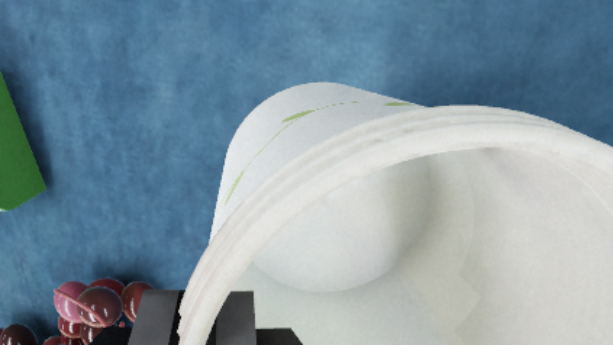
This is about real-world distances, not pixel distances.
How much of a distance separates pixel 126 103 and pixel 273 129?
15.1 cm

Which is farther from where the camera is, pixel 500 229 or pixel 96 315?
pixel 96 315

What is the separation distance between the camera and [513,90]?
0.19 metres

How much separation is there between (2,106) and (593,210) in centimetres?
25.1

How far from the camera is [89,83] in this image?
0.822 ft

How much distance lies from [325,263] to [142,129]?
12.9cm

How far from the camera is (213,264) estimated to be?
0.241 ft

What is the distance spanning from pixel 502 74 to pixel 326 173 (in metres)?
0.14

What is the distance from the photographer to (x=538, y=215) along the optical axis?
11.1cm

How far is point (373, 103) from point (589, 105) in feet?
0.36

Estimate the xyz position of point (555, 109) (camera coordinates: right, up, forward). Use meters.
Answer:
(0.074, 0.019, 0.192)

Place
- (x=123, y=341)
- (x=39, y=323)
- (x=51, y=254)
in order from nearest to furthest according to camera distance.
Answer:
(x=123, y=341), (x=51, y=254), (x=39, y=323)

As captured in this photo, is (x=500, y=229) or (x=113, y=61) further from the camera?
(x=113, y=61)

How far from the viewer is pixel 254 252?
0.07m

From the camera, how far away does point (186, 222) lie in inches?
10.35

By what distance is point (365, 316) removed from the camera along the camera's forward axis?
0.15 m

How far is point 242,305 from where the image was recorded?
0.08 metres

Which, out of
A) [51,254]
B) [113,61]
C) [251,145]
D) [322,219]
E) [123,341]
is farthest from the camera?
[51,254]

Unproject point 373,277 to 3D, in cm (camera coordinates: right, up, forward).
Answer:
(1.6, -2.6, 15.6)

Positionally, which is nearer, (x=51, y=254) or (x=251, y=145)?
(x=251, y=145)

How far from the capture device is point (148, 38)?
0.759ft

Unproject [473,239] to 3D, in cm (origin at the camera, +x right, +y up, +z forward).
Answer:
(3.5, -1.4, 13.6)

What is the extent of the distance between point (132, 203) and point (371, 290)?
0.493 feet
